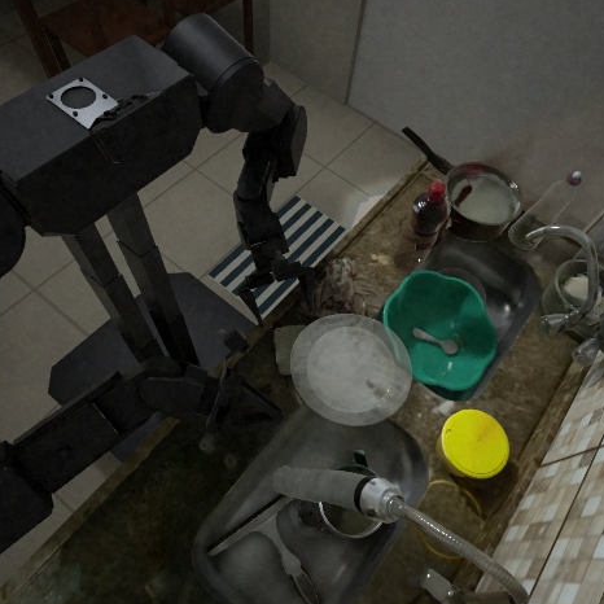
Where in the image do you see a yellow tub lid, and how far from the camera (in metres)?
[477, 455], 0.755 metres

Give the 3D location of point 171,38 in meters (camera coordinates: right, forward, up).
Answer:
(-0.174, 0.657, 0.355)

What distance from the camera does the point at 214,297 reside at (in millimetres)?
1689

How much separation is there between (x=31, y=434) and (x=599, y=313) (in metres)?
1.00

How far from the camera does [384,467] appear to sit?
94.3 centimetres

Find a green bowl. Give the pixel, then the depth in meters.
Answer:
(477, 346), 1.049 meters

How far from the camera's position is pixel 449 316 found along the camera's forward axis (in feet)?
3.61

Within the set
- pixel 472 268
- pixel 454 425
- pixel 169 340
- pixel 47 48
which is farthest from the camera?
pixel 47 48

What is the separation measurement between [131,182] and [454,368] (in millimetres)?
768

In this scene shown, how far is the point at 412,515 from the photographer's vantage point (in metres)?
0.46

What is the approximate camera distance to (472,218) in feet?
3.30

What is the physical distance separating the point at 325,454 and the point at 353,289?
348 mm

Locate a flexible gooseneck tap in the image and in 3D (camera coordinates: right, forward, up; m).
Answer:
(376, 493), at (0.084, 0.506, -0.214)

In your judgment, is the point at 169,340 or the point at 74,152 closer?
the point at 74,152

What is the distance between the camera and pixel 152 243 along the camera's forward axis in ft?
3.21

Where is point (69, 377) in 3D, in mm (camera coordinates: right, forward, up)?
(-739, 1509, -246)

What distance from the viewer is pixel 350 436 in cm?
96.9

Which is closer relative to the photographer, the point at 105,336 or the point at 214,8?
the point at 105,336

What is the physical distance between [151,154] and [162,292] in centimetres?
52.5

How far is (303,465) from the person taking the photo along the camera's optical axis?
36.84 inches

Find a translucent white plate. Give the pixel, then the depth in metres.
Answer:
(367, 366), 0.873 metres
